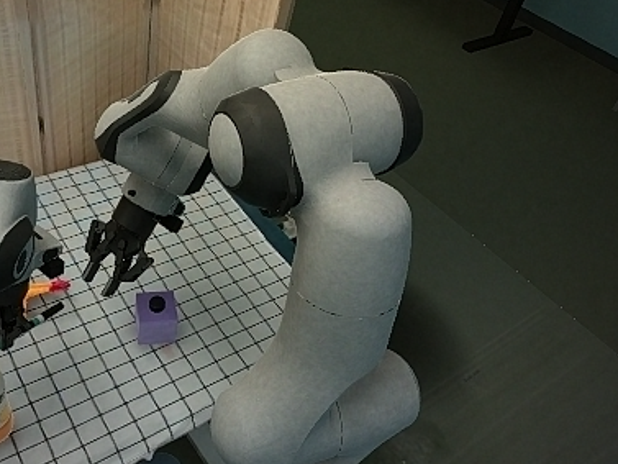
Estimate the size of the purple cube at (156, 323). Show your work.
True size ≈ 9.8 cm
Edges: (155, 292), (158, 344)
Size in the image = √((158 - 155)² + (344 - 292)²) = 52 px
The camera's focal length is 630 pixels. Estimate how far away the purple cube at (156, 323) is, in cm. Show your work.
Depth = focal length · true size / size in the image = 630 · 9.8 / 52 = 118.7 cm
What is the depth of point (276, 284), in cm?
133.7
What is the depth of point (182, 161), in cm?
92.1
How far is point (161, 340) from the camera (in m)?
1.185
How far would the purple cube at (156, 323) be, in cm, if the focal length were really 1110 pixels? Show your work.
Depth = focal length · true size / size in the image = 1110 · 9.8 / 52 = 209.2 cm
